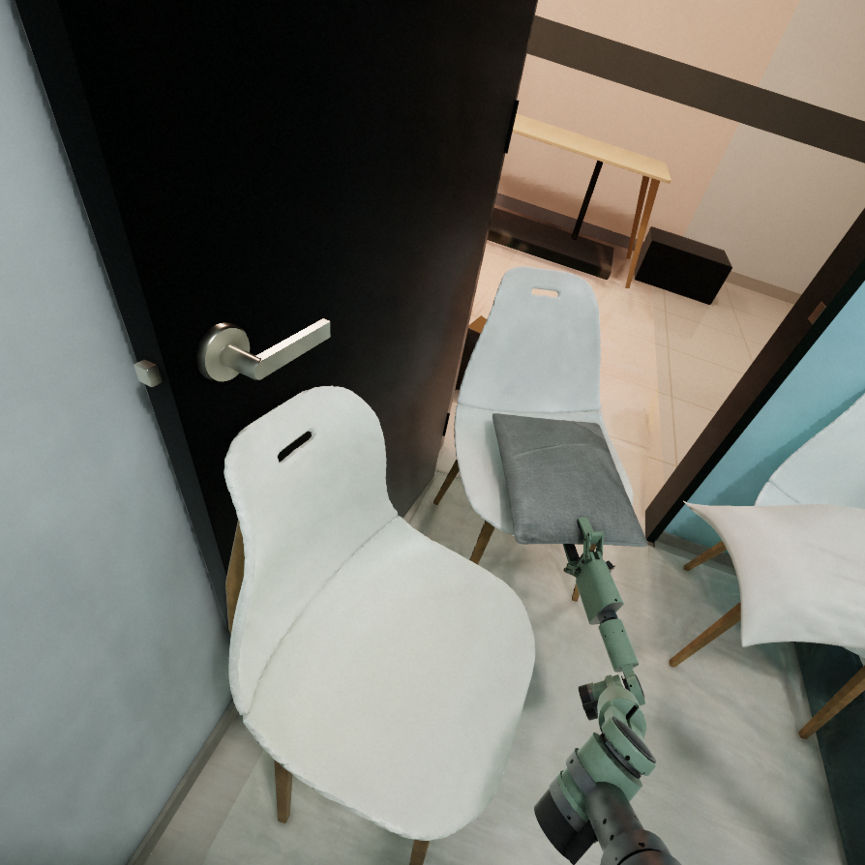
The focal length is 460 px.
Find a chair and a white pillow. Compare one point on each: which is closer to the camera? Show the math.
Chair: at (362, 694), depth ≈ 71.1 cm
White pillow: at (815, 587), depth ≈ 87.8 cm
Compare the depths: 71.1 < 87.8
Closer: chair
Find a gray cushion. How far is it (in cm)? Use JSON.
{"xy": [540, 476], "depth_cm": 103.6}
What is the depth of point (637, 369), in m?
2.623
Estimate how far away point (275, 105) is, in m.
0.413
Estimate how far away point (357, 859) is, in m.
0.883
